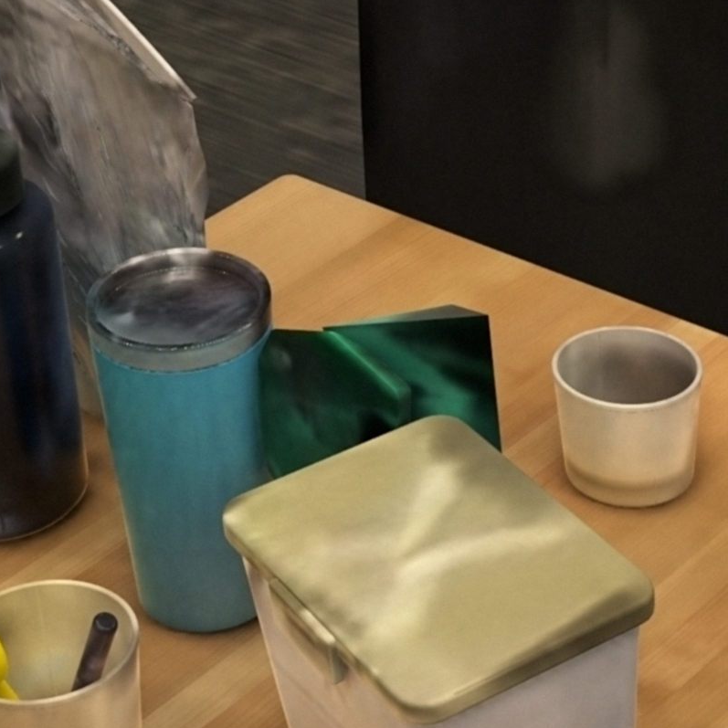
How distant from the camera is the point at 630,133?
1.675 metres

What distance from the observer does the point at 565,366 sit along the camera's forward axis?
1.276 meters

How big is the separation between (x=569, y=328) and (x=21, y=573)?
356 mm

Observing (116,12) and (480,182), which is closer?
(116,12)

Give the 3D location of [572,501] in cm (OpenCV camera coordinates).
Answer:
(10.7, 7.1, 126.8)

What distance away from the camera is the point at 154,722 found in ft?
3.753

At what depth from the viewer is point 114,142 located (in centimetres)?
122.0

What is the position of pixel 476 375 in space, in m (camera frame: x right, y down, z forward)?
(0.049, 0.005, 1.076)

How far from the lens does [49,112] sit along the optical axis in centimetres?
127.3

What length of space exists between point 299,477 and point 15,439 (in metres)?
0.253

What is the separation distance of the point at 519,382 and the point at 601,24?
0.372 m

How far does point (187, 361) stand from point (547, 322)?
36.4cm

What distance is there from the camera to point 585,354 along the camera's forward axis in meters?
1.285

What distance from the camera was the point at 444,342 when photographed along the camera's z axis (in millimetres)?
1070

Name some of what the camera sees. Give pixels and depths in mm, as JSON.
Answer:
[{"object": "small white cup", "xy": [620, 375], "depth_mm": 1295}, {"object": "dark rod", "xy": [94, 649], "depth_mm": 967}]

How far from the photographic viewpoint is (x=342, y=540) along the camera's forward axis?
3.248 feet

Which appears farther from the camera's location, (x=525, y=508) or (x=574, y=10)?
(x=574, y=10)

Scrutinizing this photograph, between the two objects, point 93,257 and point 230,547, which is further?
point 93,257
